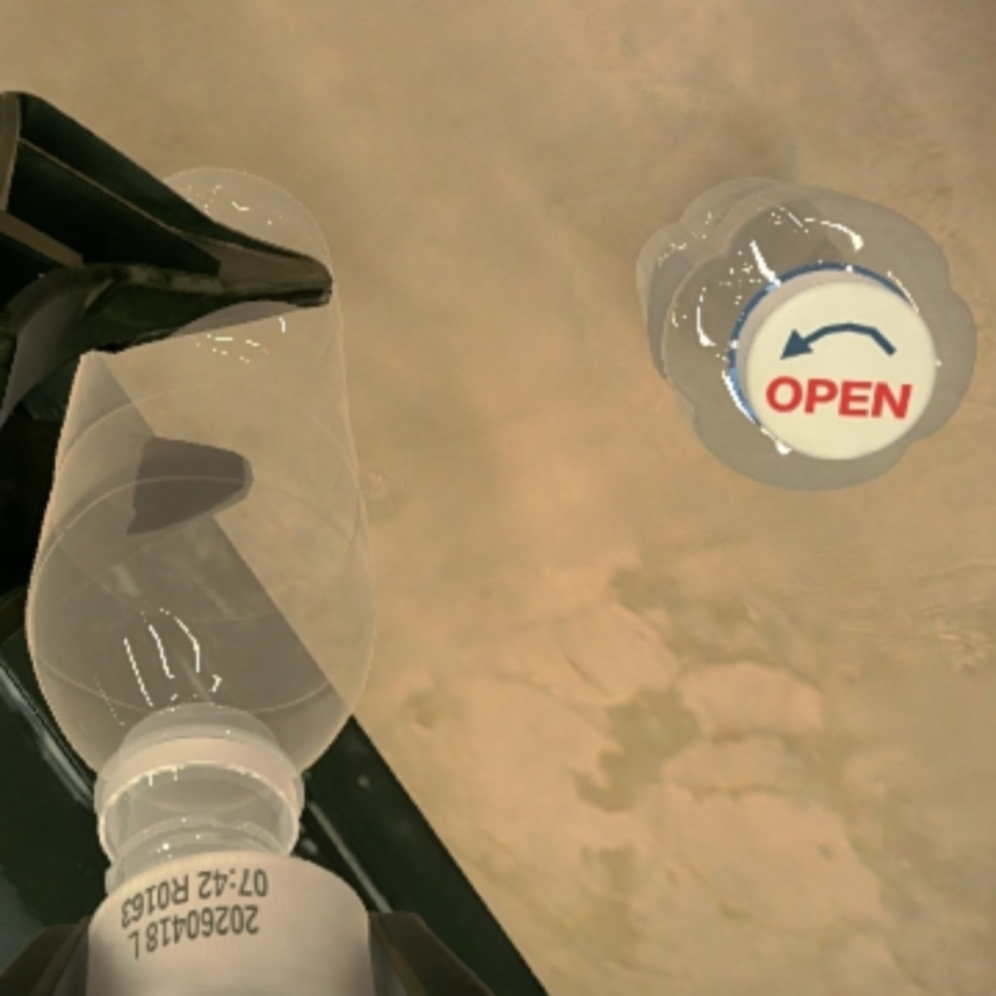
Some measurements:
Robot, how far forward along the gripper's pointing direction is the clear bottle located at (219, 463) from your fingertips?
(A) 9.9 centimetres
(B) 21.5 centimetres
(A) 9.9 centimetres
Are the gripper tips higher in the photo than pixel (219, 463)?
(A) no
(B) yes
(A) no
